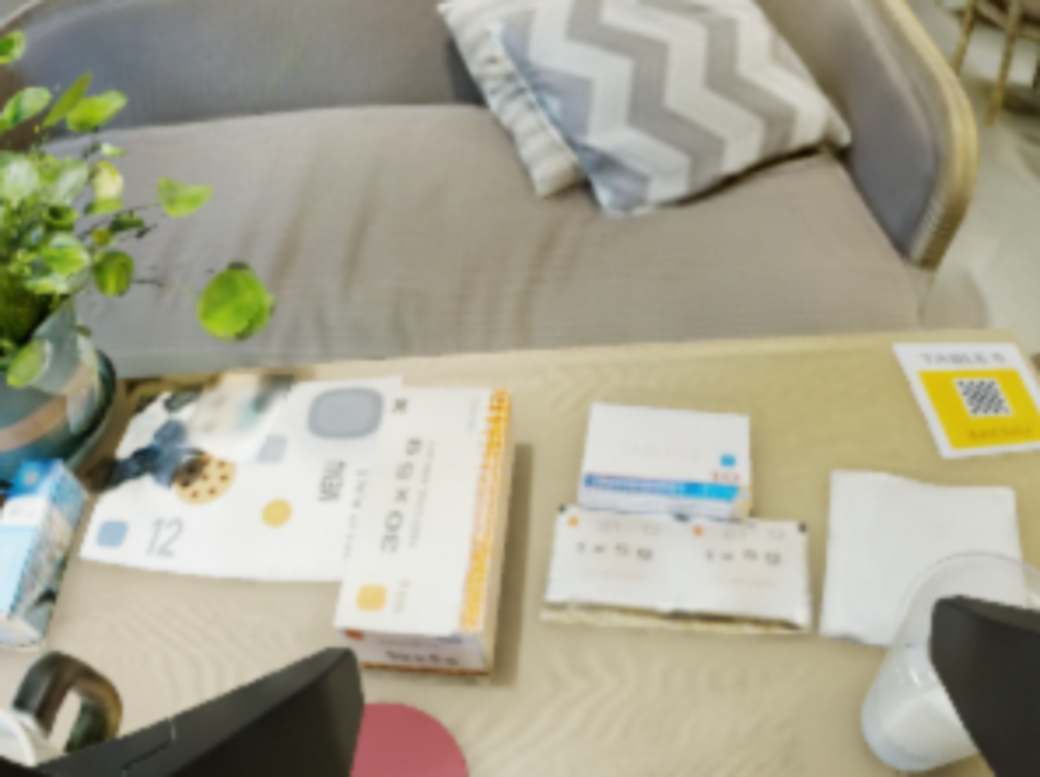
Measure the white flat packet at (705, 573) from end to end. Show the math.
Physical span ≈ 14.9 cm
Edges: (550, 563), (808, 580)
Span in the image = √((808 − 550)² + (580 − 563)²) = 259 px
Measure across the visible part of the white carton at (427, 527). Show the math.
Physical span ≈ 7.9 cm
Edges: (357, 520), (503, 536)
Span in the image = √((503 − 357)² + (536 − 520)²) = 147 px
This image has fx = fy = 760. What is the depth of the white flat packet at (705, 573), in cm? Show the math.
Depth = focal length × physical span ÷ span in the image = 760 × 14.9 ÷ 259 = 43.7 cm
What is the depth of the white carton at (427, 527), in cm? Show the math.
Depth = focal length × physical span ÷ span in the image = 760 × 7.9 ÷ 147 = 40.8 cm
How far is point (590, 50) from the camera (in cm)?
104.4
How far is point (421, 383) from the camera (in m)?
0.539
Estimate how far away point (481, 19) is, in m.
1.163
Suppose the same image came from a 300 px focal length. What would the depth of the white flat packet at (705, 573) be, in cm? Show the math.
Depth = focal length × physical span ÷ span in the image = 300 × 14.9 ÷ 259 = 17.3 cm
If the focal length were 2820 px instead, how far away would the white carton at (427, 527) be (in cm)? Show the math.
Depth = focal length × physical span ÷ span in the image = 2820 × 7.9 ÷ 147 = 151.6 cm
